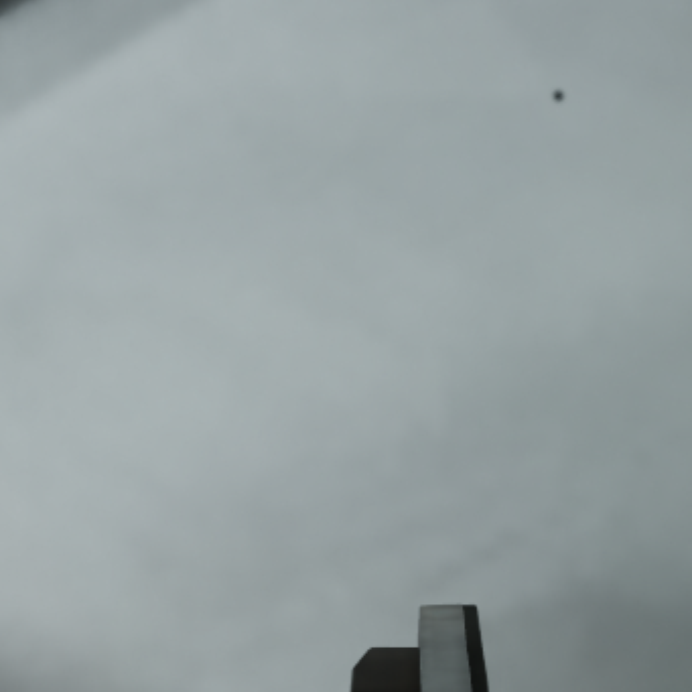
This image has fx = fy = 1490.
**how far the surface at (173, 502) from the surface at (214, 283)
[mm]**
Roughly 46 millimetres.

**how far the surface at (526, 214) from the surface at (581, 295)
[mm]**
Roughly 19 millimetres.

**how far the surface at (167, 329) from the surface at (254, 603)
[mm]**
Roughly 60 millimetres.

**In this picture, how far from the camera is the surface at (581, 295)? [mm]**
About 286 millimetres.

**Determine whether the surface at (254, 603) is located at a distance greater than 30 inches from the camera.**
No

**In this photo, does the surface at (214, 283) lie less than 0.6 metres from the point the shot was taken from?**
Yes

